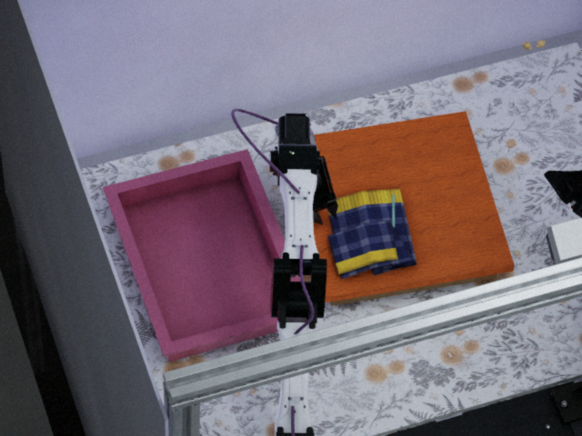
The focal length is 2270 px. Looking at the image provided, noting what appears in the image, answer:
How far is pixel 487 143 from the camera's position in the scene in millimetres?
4430

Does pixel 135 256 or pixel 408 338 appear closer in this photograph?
pixel 408 338

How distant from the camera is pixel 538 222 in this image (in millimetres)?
4338

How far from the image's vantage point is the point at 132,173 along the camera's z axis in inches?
171.54

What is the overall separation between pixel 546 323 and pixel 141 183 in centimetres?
80.3

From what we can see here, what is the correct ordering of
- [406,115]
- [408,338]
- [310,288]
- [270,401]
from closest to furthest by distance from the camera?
1. [408,338]
2. [310,288]
3. [270,401]
4. [406,115]

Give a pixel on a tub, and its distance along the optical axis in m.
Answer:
(187, 267), 4.244 m

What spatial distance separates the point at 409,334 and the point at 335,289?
1.098 meters

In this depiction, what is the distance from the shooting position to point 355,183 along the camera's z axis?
428.1 centimetres

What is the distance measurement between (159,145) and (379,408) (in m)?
0.706

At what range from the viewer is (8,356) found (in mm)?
4131

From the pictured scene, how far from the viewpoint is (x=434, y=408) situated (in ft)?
13.494

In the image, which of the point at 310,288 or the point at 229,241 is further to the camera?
the point at 229,241

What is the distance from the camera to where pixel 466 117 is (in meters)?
4.373

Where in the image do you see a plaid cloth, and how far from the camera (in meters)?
(354, 240), 4.184 meters

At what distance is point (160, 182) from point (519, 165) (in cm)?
70.4

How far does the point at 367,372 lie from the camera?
4.146 metres

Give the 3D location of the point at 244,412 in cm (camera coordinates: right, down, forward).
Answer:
(-8.5, 35.2, 409.1)

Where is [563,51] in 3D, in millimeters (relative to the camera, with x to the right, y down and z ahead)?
(548, -336, 4560)
